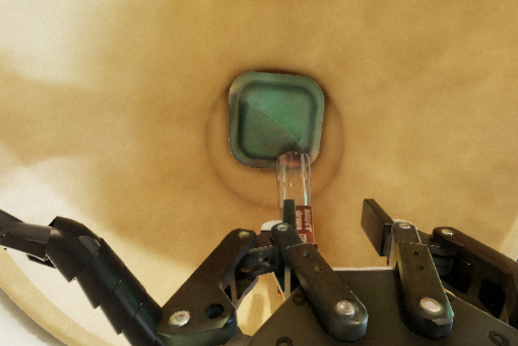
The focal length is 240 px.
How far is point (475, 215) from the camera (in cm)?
16.1
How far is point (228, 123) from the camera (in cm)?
24.6
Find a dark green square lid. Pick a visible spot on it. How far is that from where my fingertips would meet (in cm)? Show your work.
Where the fingertips would meet: at (327, 210), depth ≈ 17.2 cm
Dark green square lid: at (279, 118), depth ≈ 24.1 cm
Forward = object depth - fingertip depth = 24.1 - 17.2 = 6.9 cm
Right of the fingertips ≈ -3.7 cm
Down from the fingertips ≈ -8.3 cm
Total distance = sqrt(forward^2 + right^2 + down^2) = sqrt(6.9^2 + (-3.7)^2 + (-8.3)^2) = 11.4 cm
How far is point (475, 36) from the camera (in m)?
0.129
